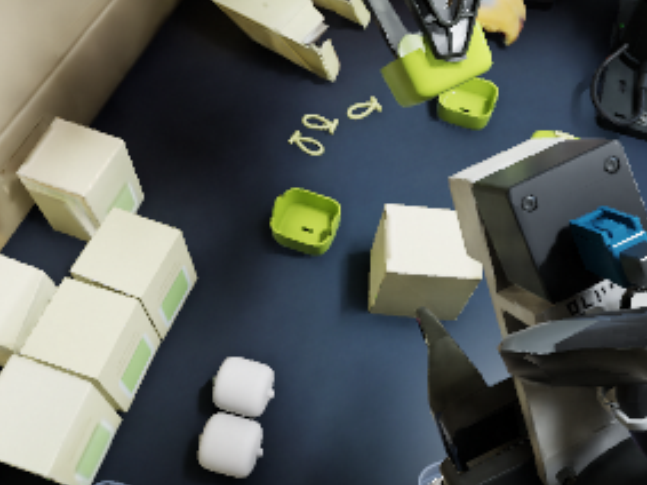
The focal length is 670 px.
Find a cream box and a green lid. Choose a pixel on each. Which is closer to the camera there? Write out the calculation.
Cream box: pixel (69, 177), depth ≈ 44.7 cm
Green lid: pixel (412, 69), depth ≈ 27.7 cm
Comparison: 27.7 < 44.7
Answer: green lid
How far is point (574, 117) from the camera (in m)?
0.577
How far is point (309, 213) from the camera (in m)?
0.514
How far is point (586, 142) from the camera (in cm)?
15.9
